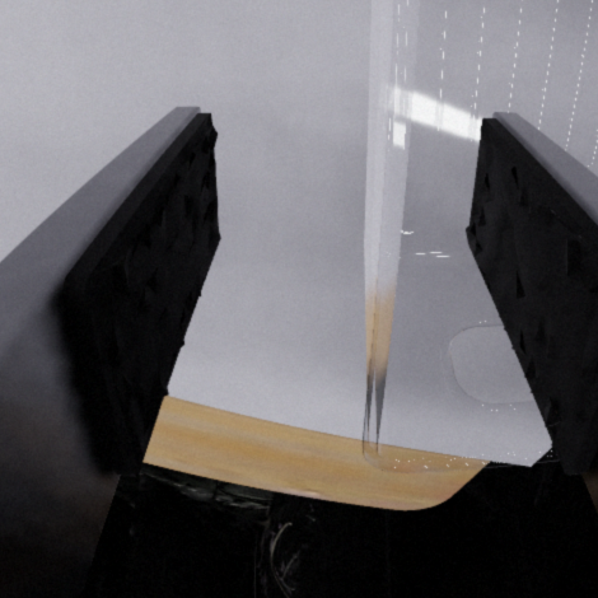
Does the point at <298, 209> lie farther from the camera than the point at <183, 43>? Reply YES or NO.

YES.

Give the 3D distance separating the point at <230, 144> and the point at <507, 397>. (in inches)

6.1 inches.

Depth of the point at <230, 144> from the viewer, in inches?

6.1 inches.

How far apart are the point at <183, 43> and the point at <298, 209> in real space, point to point, in inches?

2.3 inches.

